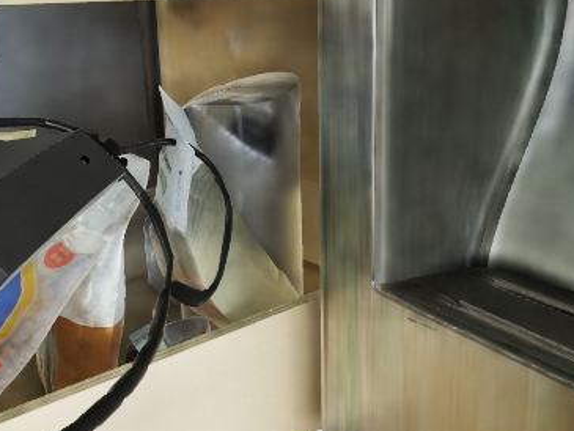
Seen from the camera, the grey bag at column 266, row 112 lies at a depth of 58 cm.
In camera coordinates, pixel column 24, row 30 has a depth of 67 cm.
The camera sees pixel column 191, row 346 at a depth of 44 cm.
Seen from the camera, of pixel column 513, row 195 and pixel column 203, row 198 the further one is pixel column 203, row 198.
